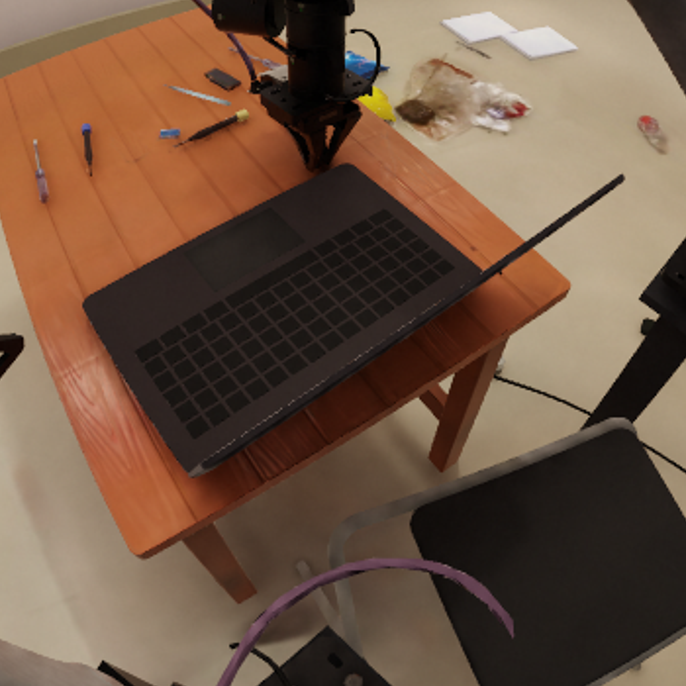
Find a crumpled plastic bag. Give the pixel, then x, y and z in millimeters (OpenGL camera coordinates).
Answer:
(434, 104), at (224, 595, -1422)

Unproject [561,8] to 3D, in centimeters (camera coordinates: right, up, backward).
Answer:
(80.9, 124.5, -192.1)

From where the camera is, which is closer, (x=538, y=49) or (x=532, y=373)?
(x=532, y=373)

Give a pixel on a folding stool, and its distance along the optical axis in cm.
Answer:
(590, 551), 49.9 cm

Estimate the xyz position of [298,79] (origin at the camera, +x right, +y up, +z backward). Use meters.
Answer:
(-0.045, 0.250, -0.539)

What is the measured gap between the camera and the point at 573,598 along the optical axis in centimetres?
47.5

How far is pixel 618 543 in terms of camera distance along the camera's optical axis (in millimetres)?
502

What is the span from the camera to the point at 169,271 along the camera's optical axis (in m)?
0.54

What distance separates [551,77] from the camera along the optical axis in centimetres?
160.3

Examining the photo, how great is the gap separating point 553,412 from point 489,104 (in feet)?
3.00

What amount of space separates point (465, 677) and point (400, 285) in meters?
0.57

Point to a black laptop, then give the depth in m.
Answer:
[302,326], 0.505 m

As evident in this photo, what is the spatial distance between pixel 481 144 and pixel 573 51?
69.4cm

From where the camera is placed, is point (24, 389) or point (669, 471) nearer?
point (669, 471)

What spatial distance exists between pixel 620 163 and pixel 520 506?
3.842ft

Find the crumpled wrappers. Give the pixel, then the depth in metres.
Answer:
(496,95), 1.486 metres

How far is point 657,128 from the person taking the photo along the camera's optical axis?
145.9 centimetres

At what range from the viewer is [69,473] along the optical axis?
0.90 meters

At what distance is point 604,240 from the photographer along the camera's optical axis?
1215mm

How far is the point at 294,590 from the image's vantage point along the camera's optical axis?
0.26m

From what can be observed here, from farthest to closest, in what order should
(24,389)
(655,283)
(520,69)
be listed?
(520,69) → (24,389) → (655,283)
